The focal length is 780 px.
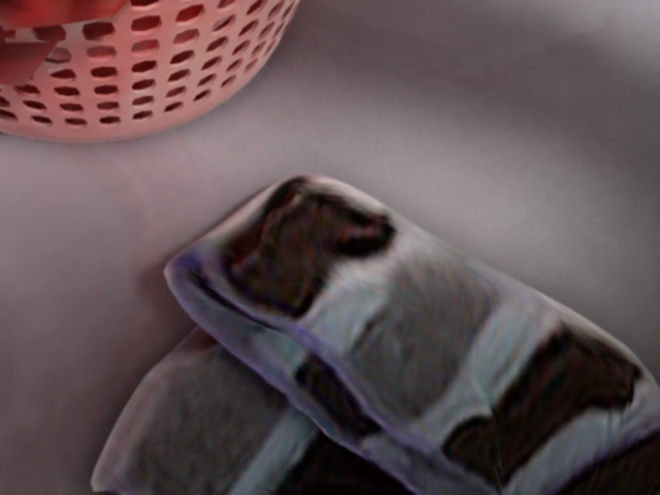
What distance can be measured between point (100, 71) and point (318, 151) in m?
0.100

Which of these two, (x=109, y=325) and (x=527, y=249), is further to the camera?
(x=527, y=249)

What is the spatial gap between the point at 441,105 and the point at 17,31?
0.203 meters

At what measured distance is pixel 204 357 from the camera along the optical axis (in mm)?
269

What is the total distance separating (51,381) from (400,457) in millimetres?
133

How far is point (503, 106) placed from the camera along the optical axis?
37.9 centimetres

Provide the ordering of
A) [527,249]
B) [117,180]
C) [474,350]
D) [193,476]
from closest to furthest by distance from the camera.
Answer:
[193,476] → [474,350] → [117,180] → [527,249]

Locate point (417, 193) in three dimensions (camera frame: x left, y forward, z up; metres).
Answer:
(-0.039, 0.352, 0.024)

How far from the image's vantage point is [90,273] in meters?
0.308

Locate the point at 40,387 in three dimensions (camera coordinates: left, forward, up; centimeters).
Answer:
(10.8, 29.0, -5.2)

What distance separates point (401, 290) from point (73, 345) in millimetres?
127

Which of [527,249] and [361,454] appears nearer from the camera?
[361,454]

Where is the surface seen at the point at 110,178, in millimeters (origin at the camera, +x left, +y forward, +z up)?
(91, 324, 29)

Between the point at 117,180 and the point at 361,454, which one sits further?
the point at 117,180

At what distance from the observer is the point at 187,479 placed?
0.850ft

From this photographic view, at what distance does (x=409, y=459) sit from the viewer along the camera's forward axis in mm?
275

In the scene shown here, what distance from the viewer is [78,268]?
308 mm

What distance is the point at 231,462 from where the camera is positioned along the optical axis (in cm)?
26.6

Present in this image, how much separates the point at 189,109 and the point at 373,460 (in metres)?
0.159

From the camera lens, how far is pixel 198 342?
276mm

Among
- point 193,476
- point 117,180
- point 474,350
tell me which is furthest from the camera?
point 117,180

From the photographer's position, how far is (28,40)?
236mm

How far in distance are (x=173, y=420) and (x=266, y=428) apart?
1.26 inches
